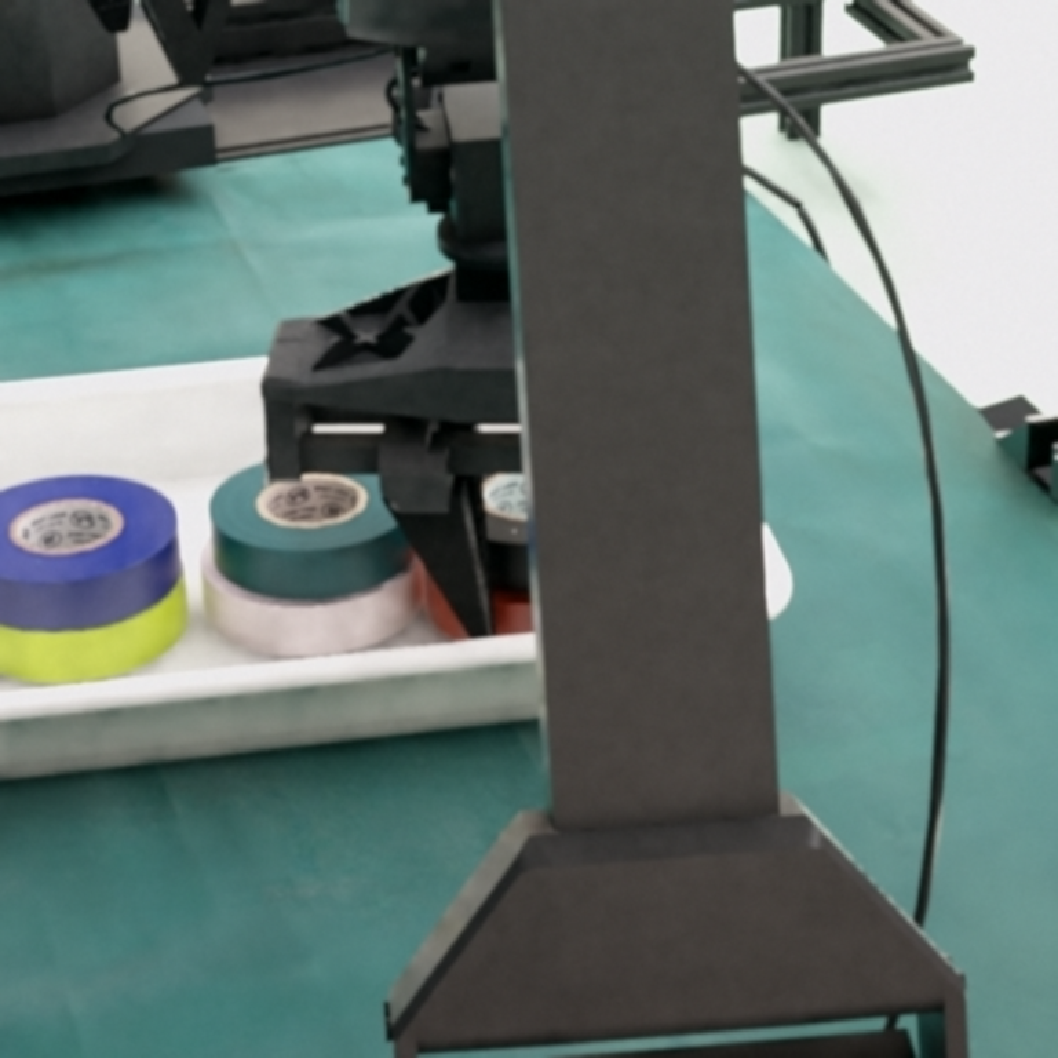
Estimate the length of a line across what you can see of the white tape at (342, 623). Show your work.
Physical size ≈ 7.3 cm
Edges: (201, 592), (418, 611)
Size in pixels = sqrt((418 - 201)^2 + (611 - 592)^2) = 218 px
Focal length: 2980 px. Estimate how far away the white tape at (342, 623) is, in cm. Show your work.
Distance from the camera = focal length * physical size / size in pixels = 2980 * 7.3 / 218 = 99.8 cm
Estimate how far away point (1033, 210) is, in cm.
154.6
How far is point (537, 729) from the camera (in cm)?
95.4
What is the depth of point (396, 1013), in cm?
52.5
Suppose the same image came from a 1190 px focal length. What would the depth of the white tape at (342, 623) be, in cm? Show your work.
Distance from the camera = focal length * physical size / size in pixels = 1190 * 7.3 / 218 = 39.8 cm
